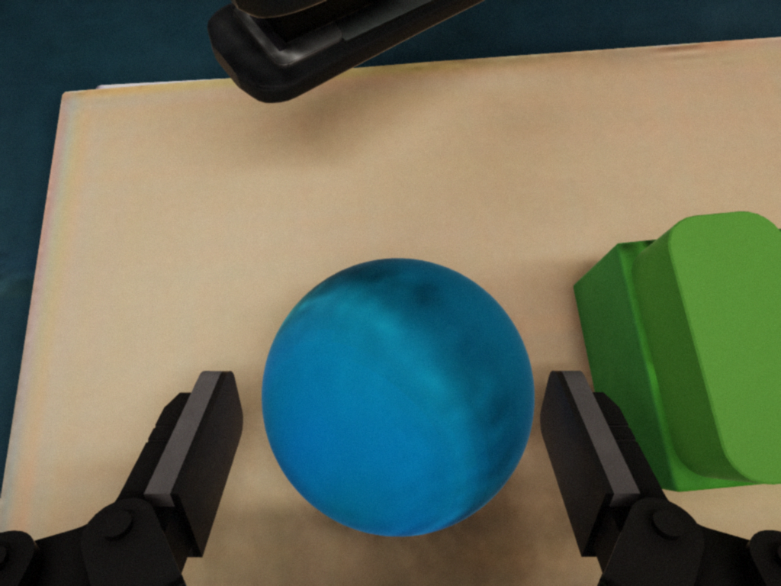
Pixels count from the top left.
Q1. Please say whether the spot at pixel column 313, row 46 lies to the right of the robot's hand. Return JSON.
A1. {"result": false}

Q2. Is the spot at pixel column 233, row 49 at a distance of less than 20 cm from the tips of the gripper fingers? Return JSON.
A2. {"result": true}

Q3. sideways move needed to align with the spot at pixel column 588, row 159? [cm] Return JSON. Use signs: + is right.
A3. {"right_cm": 7.2}

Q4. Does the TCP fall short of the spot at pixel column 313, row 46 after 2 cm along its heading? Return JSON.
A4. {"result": true}

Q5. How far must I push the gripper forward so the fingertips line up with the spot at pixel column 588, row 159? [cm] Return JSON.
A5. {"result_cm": 8.1}

